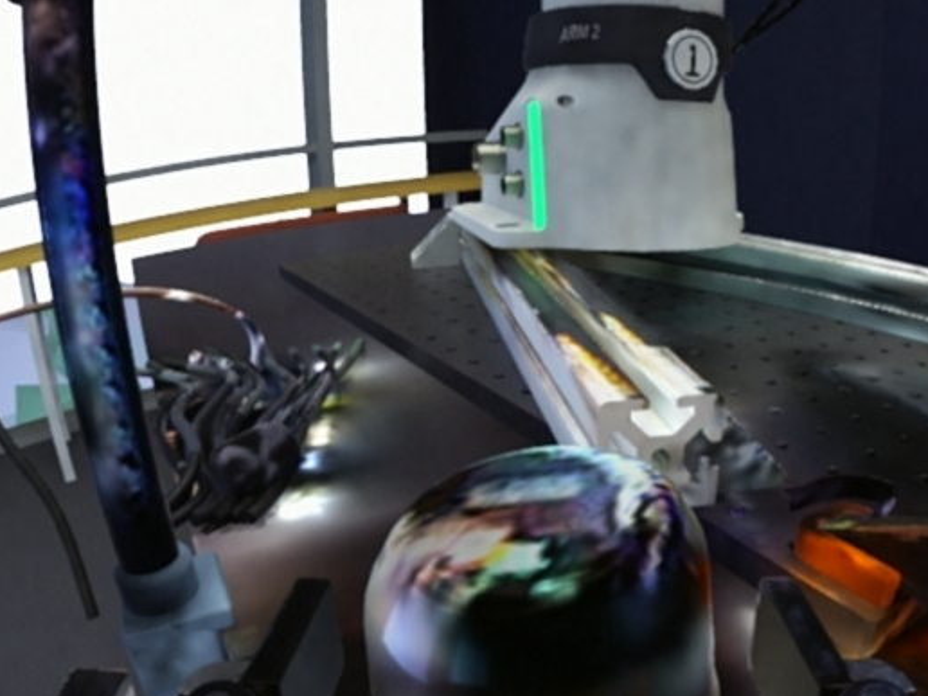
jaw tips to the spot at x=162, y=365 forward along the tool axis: 26.3 cm.
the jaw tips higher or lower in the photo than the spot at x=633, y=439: Lower.
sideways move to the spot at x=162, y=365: Left by 23.1 cm.
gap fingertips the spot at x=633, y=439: 7.3 cm.
